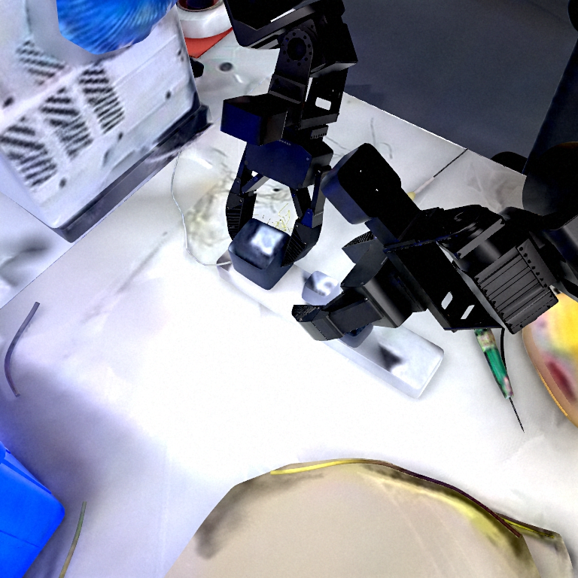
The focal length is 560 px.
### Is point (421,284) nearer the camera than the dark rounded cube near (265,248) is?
Yes

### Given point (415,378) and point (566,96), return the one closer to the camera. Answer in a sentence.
I'd say point (415,378).

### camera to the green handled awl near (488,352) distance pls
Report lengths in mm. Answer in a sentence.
The depth is 636 mm.

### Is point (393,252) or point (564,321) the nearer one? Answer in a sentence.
Point (393,252) is closer to the camera.

